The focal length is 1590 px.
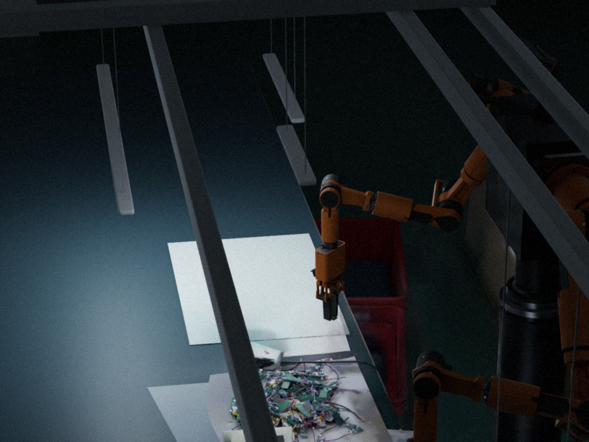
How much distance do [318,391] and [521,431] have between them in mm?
496

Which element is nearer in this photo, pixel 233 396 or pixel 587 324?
pixel 587 324

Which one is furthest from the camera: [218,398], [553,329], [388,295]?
[388,295]

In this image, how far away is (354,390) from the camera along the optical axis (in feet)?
12.57

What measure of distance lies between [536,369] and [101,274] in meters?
1.38

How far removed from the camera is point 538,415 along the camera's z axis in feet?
11.87

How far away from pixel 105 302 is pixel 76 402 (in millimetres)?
503

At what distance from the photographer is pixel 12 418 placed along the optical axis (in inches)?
147.15

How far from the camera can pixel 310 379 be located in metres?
3.85

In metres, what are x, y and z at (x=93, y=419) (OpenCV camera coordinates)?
(-0.471, 0.465, 3.729)

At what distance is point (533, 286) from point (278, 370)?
72.5cm

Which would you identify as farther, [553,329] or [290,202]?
[290,202]

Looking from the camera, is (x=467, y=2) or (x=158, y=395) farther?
(x=158, y=395)

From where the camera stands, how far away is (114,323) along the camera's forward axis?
4.15 m

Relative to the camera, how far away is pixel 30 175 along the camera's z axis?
503.2 centimetres

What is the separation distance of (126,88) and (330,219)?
6.480 ft

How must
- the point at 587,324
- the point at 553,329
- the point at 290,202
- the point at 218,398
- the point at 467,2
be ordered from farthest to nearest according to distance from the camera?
the point at 290,202, the point at 218,398, the point at 553,329, the point at 587,324, the point at 467,2

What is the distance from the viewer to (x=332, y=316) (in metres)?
4.11

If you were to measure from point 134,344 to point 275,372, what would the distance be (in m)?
0.40

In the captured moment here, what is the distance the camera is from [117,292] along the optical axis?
169.60 inches

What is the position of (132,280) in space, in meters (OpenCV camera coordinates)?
(-0.445, 0.164, 4.371)

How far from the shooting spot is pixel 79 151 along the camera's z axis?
5211mm

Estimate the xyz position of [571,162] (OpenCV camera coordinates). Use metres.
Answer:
(0.565, -0.119, 3.246)
